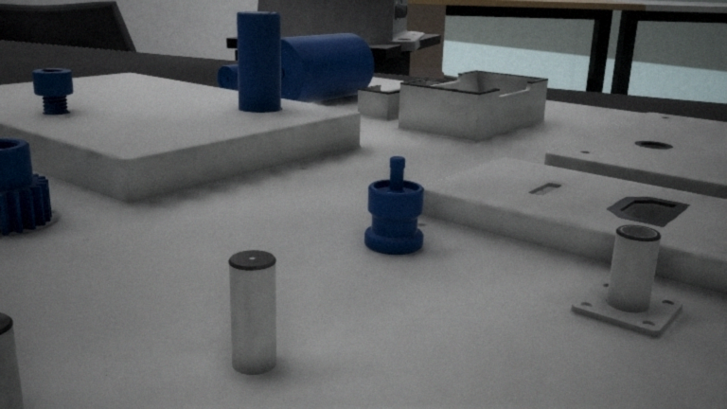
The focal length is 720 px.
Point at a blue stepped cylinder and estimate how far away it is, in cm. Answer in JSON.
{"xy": [390, 236], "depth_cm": 17.3}
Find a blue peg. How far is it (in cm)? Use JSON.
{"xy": [250, 37], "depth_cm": 26.1}
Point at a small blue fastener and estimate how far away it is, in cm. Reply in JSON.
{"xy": [49, 84], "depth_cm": 24.9}
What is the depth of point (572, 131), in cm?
32.3
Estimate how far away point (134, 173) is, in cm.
20.0
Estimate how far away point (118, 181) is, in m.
0.201
